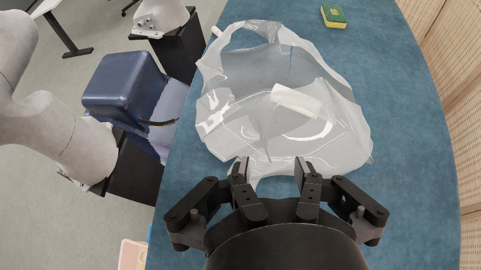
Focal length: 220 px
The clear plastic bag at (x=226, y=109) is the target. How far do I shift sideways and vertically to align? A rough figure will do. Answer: left 7cm / up 2cm
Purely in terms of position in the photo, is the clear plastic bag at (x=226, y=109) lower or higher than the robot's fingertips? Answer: higher
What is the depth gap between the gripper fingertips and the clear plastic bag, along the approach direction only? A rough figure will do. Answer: roughly 18cm
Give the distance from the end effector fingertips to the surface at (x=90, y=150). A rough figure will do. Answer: roughly 39cm
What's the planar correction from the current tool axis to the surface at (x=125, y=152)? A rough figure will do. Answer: left 34cm / down 9cm
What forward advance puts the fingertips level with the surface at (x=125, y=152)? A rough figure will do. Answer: roughly 24cm
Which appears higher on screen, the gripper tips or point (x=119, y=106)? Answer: point (x=119, y=106)
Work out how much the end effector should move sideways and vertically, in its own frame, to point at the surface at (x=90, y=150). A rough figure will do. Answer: left 36cm / down 5cm
